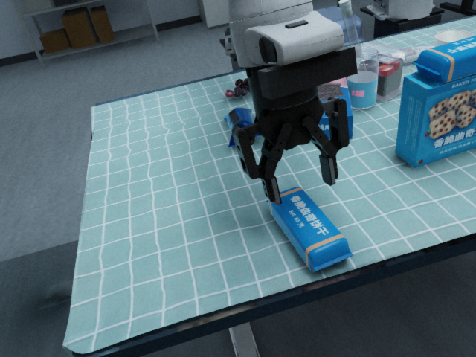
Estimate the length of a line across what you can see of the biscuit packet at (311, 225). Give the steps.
Physical size ≈ 5.7 cm
Endpoints: (290, 241), (326, 216)
Size in the image = √((326 - 290)² + (241 - 216)²) = 44 px
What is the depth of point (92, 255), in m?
0.539
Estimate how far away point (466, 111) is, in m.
0.554
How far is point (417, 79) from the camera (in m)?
0.534
